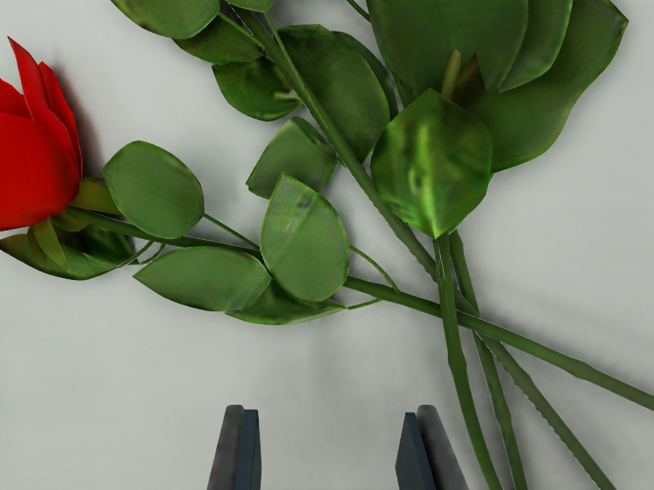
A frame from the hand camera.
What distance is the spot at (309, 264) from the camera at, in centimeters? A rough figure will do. 17
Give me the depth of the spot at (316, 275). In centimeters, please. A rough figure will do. 17
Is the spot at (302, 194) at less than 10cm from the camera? no
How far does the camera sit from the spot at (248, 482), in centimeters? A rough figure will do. 8
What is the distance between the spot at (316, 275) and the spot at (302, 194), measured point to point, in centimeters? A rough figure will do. 3
